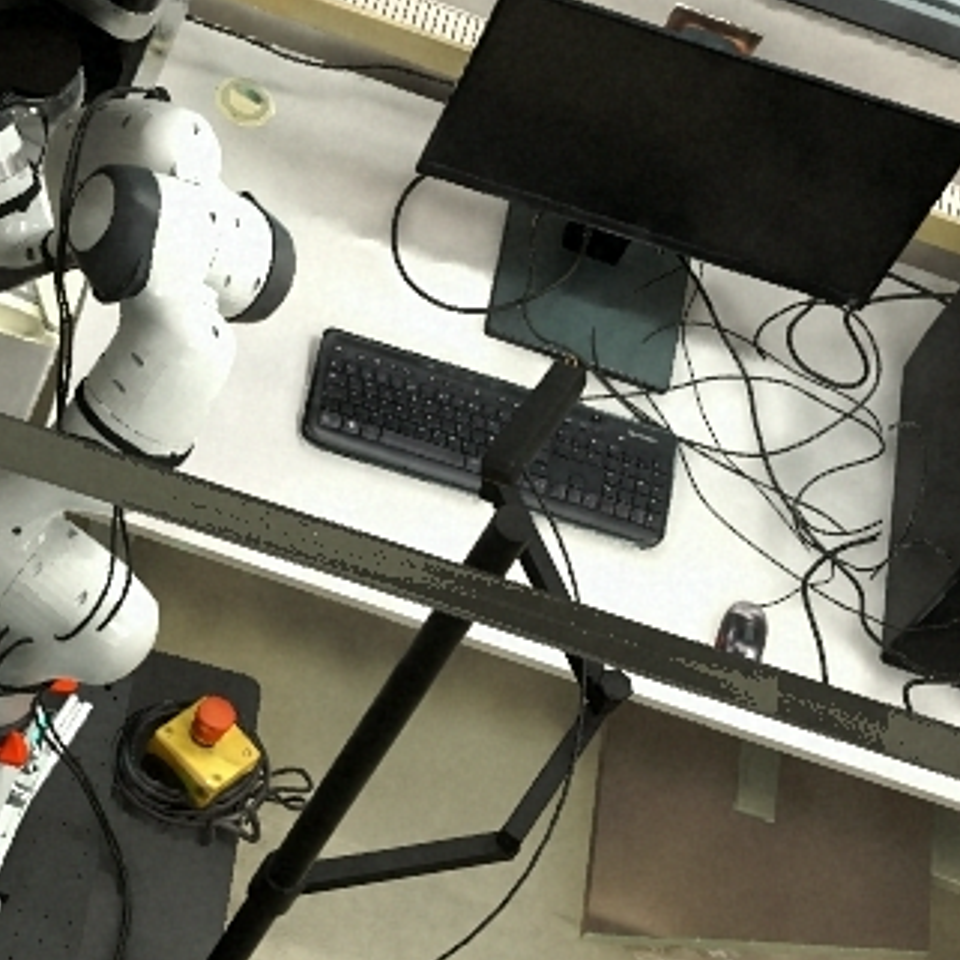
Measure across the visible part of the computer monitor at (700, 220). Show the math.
Real size: about 56.6 cm
Opposite edges: (437, 125), (879, 286)
Size in pixels = sqrt((879 - 437)^2 + (286 - 125)^2) = 470 px
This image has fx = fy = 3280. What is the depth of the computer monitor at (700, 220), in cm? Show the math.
Depth = focal length * real size / size in pixels = 3280 * 56.6 / 470 = 395.0 cm
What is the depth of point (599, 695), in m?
3.075
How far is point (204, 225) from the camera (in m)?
2.866
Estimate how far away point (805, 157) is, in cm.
373.7
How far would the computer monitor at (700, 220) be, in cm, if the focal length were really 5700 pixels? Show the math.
Depth = focal length * real size / size in pixels = 5700 * 56.6 / 470 = 686.4 cm
